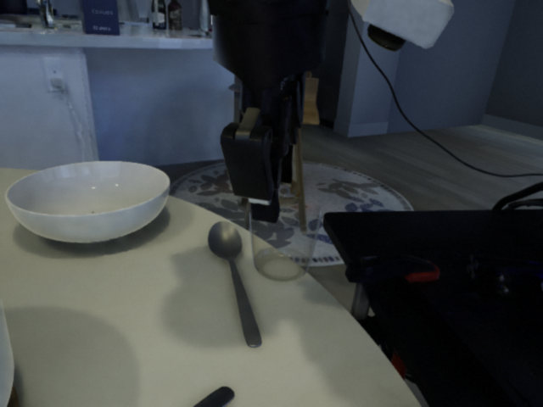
If you measured from the camera, would the silver spoon at pixel column 227, row 236 or the clear cup at pixel column 289, row 245 be closer?
clear cup
Tell me the distance from the camera to the white bowl at pixel column 66, row 208. [cm] No need to be exact. Digits only.
51
Looking at this photo, is the surface at column 264, row 174 or the surface at column 134, row 287 farther from where the picture was taken?
surface at column 134, row 287
Tell me the distance from the viewpoint to the surface at column 189, row 226. [cm] No need to be exact. Digits only.
51
What's the distance to the surface at column 280, row 4 from the camera position in cm? No need to be exact. Digits only.
22
Estimate depth: the surface at column 25, row 254. [cm] No need to be exact. Digits only.
43
